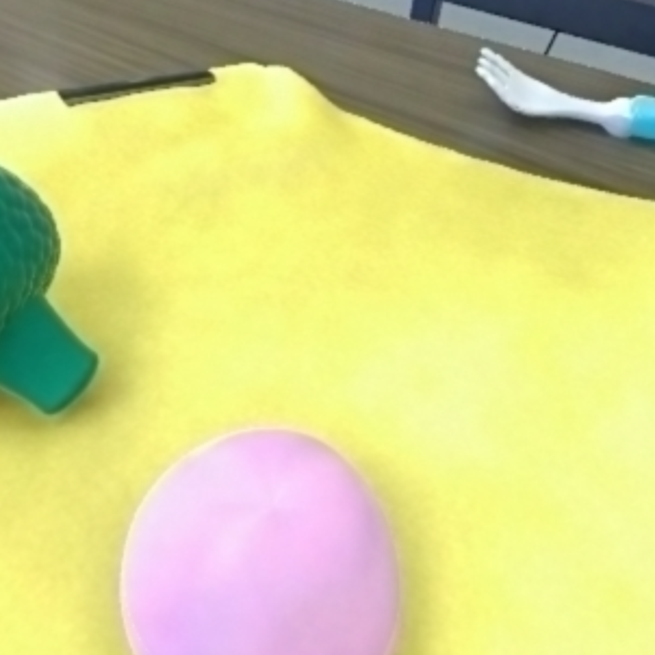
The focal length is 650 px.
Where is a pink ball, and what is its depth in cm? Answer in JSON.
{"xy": [257, 523], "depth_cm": 7.9}
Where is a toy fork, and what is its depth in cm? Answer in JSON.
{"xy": [502, 76], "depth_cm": 21.0}
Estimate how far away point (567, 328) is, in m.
0.15
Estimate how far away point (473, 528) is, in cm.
12.3
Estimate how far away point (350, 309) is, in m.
0.16
